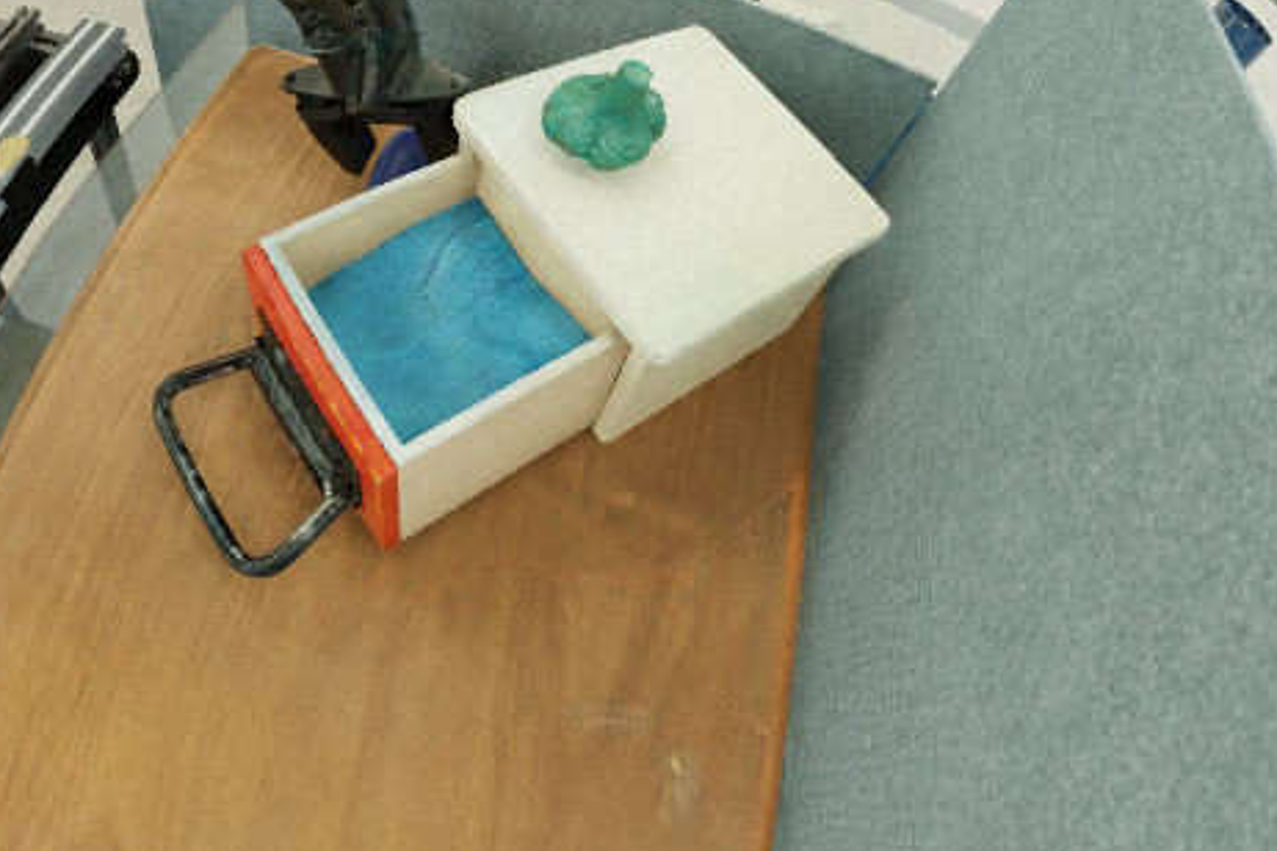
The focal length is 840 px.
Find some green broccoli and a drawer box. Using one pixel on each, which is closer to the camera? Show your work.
Green broccoli: at (587, 109), depth ~ 32.6 cm
Drawer box: at (778, 200), depth ~ 37.7 cm
Compare the depths: 32.6 < 37.7
Closer: green broccoli
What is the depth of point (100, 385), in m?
0.319
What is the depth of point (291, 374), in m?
0.304
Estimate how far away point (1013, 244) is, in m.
0.317
